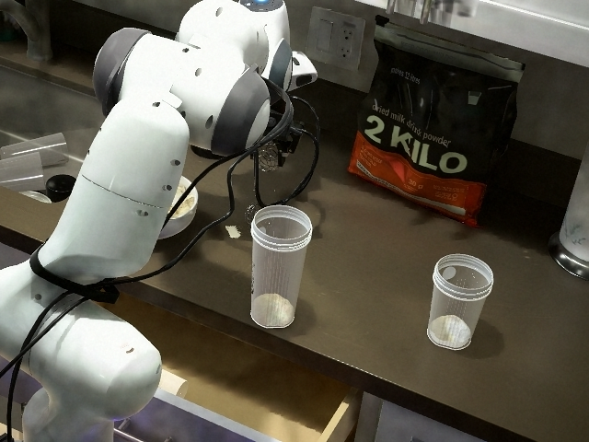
Question: What's the distance to the white cylinder at 576,269 from the camera position (feet)? Round it. Reply in plain English.
Answer: I'd say 6 ft.

Question: Checking: how far is the tall clear cup at 279,266 from my camera right now (feet)? Round it. Reply in plain English.
Answer: 5 ft.

Question: How far away does point 133,324 sit from the point where this was shot (feet)? Round it. Reply in plain English.
Answer: Roughly 6 ft.

Question: Is it the case that the short clear cup at 451,329 is closer to the camera than point 393,203? Answer yes or no.
Answer: Yes.

Question: How far away does point 55,331 sit from the point where this was shot (feet)? Round it. Reply in plain English.
Answer: It's 4 ft away.

Question: Give me the range from the camera to point 243,432. Give it in feet. Round it. Reply in plain English.
Answer: The camera is 5 ft from point 243,432.

Question: Depth reading at point 339,155 (feet)? Round it. Reply in plain English.
Answer: Roughly 7 ft from the viewpoint.

